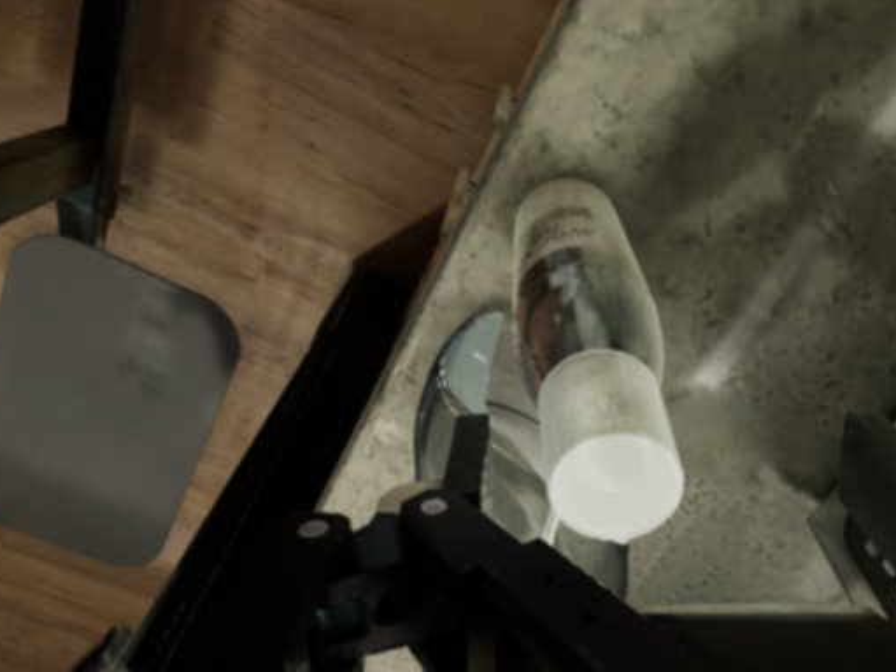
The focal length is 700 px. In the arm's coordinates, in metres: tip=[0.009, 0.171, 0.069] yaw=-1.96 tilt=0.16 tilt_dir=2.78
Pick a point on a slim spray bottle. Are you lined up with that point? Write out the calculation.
Slim spray bottle: pixel (586, 306)
Spot straight below the gripper: (639, 383)
Error right in the picture ≈ -0.012 m
Error up in the picture ≈ 0.010 m
Picture right, in the arm's axes = (cos(yaw), sin(yaw)) = (cos(-1.96), sin(-1.96)) = (-0.379, -0.925)
Picture up, in the arm's axes = (-sin(yaw), cos(yaw)) = (0.925, -0.379)
Move = error right · picture right + error up · picture up = -0.012 · (-0.379, -0.925) + 0.010 · (0.925, -0.379) = (0.014, 0.007) m
New position = tip + move = (0.009, 0.171) + (0.014, 0.007) = (0.023, 0.178) m
Length of the move = √(0.014² + 0.007²) = 0.016 m
Lined up (within 0.02 m)? 0.016 < 0.02, so yes
